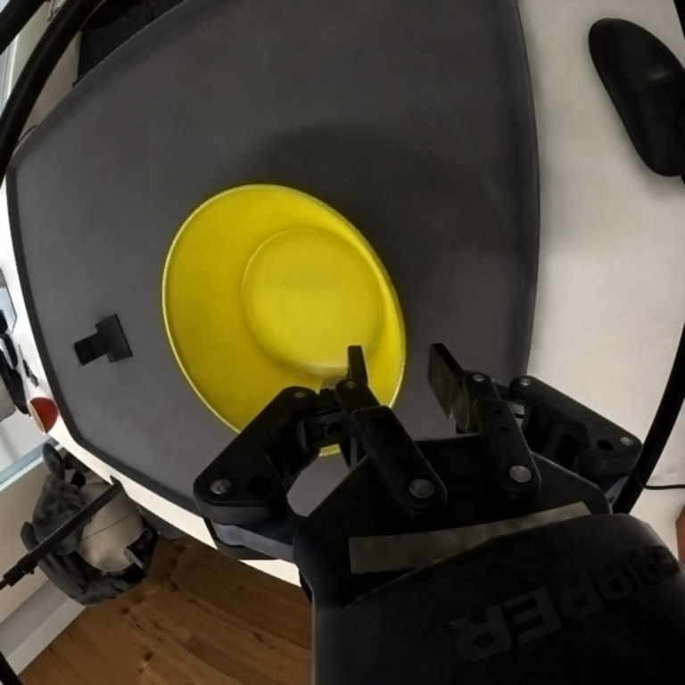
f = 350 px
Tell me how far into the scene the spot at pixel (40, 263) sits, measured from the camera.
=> 17.1 inches
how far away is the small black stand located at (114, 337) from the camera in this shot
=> 15.1 inches
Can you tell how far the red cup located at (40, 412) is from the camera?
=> 23.0 inches
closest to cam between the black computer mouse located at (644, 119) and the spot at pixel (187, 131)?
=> The black computer mouse located at (644, 119)
